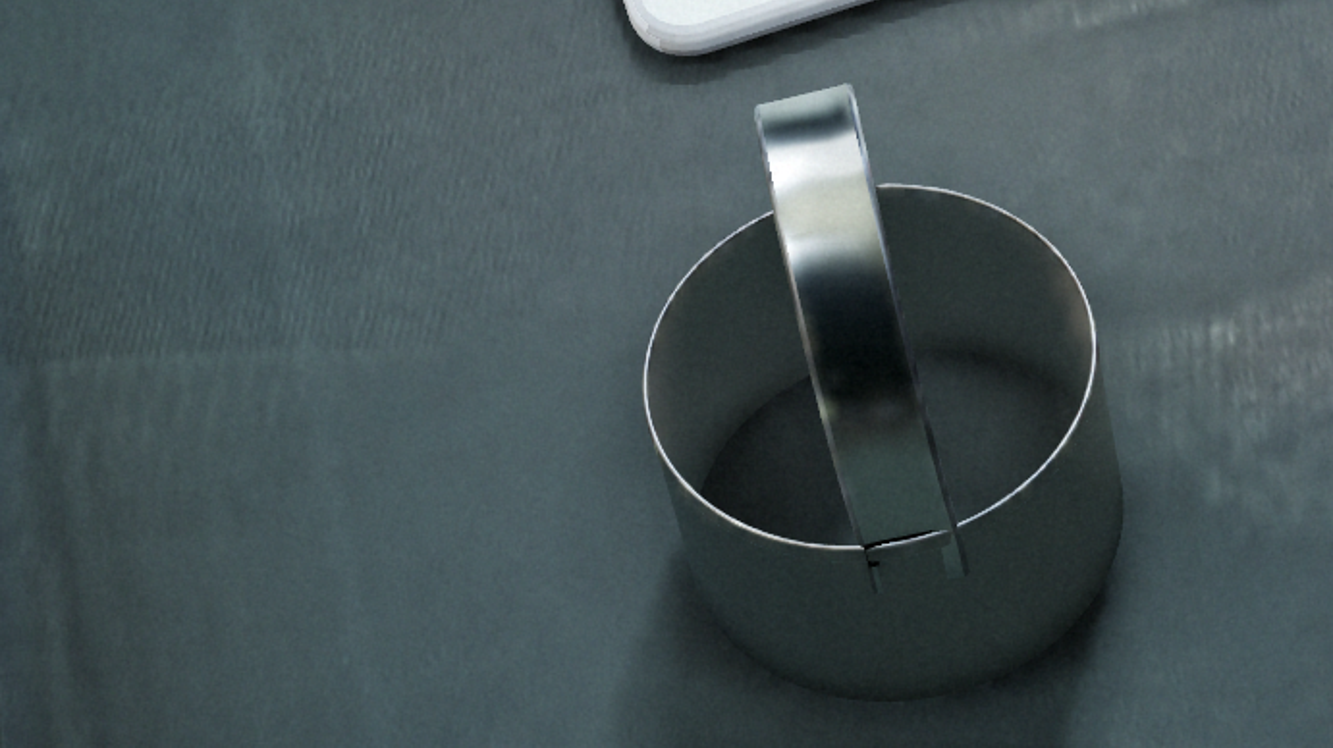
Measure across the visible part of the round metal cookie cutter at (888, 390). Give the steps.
True span ≈ 5.7 cm
Endpoints: (654, 446), (1097, 341)
Span in pixels = √((1097 - 654)² + (446 - 341)²) = 455 px
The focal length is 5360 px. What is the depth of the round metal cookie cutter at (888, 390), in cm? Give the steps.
Depth = focal length × true span / span in pixels = 5360 × 5.7 / 455 = 67.1 cm
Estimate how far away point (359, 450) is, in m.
0.700
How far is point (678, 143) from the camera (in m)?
0.724
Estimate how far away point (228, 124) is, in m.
0.738
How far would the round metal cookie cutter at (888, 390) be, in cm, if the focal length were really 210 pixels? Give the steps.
Depth = focal length × true span / span in pixels = 210 × 5.7 / 455 = 2.6 cm
